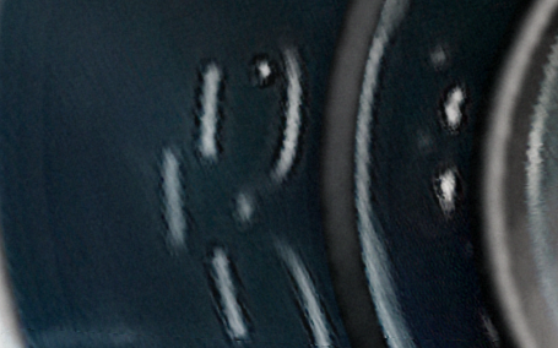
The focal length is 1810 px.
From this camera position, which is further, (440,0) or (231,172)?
(440,0)

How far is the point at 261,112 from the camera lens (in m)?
0.269

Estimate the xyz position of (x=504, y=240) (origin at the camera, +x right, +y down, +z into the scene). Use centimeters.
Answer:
(3.9, 1.1, 31.0)

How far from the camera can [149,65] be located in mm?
247

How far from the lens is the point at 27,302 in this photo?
0.216m

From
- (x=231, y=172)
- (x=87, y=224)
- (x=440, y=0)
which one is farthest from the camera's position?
(x=440, y=0)

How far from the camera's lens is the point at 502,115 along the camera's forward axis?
0.314 meters

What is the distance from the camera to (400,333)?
280 mm

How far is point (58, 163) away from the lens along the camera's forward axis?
0.229 metres

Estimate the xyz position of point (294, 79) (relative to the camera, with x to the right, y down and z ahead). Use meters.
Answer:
(0.002, -0.015, 0.276)

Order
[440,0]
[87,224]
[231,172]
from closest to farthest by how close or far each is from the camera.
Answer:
[87,224]
[231,172]
[440,0]

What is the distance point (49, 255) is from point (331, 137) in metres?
0.072

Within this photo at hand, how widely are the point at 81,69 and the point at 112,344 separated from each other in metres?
0.037

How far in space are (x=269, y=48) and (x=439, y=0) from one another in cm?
3.9

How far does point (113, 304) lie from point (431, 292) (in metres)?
0.079

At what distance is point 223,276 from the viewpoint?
25.3cm

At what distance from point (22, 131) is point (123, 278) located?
0.078ft

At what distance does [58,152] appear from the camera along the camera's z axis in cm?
23.0

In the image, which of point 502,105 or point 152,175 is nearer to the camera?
point 152,175

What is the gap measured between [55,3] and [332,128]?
66 millimetres

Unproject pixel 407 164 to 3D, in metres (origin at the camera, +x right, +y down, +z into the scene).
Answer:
(0.021, -0.002, 0.296)

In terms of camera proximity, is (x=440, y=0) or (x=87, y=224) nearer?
(x=87, y=224)

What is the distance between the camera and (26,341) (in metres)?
0.213
